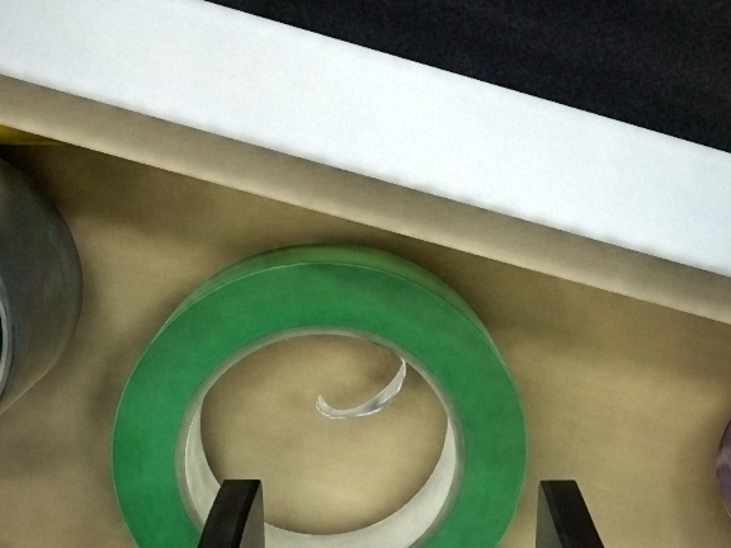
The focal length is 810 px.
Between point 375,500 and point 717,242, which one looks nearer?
point 717,242

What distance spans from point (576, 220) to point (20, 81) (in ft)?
0.339

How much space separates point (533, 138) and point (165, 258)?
14.2cm

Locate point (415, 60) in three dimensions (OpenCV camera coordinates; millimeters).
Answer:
(57, -245, 927)

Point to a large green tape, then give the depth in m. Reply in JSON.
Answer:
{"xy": [149, 452], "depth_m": 0.228}

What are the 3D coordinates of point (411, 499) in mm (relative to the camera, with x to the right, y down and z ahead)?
(15, 72, 258)

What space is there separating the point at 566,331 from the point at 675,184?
0.119 m

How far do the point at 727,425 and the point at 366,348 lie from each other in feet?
0.378

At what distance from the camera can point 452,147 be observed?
0.130m

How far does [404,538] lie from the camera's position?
241 millimetres

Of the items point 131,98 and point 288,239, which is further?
point 288,239

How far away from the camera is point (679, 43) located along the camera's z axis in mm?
919

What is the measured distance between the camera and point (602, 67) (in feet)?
3.040

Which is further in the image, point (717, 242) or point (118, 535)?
point (118, 535)

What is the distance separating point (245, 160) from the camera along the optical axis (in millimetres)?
154

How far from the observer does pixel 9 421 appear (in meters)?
0.254

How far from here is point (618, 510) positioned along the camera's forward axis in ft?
0.852

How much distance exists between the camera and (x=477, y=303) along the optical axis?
0.244 meters
